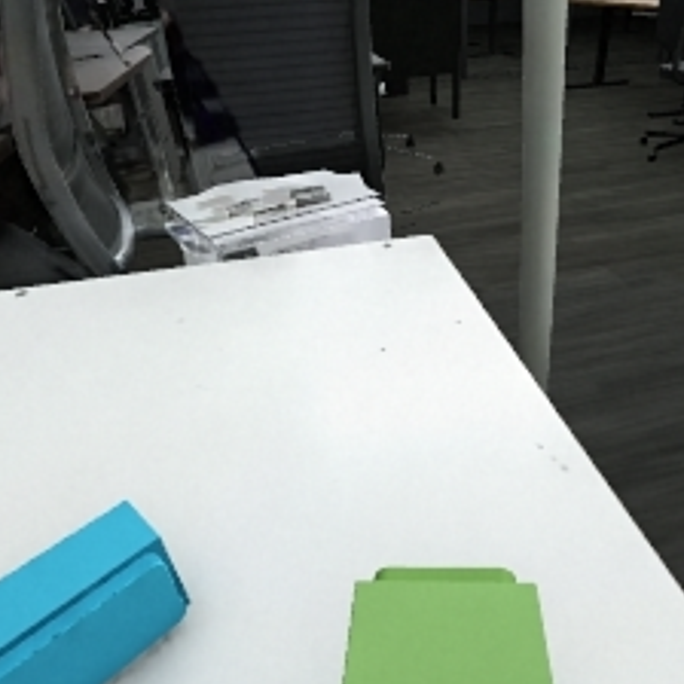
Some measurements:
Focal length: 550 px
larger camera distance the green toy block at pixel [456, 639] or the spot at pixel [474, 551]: The spot at pixel [474, 551].
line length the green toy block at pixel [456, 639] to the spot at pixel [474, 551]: 8.9 cm.
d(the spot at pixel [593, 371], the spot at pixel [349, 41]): 109.3 cm.
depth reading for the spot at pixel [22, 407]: 26.2 cm.
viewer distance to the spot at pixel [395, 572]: 10.0 cm.
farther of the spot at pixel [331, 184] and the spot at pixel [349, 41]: The spot at pixel [349, 41].
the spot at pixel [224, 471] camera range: 21.3 cm.
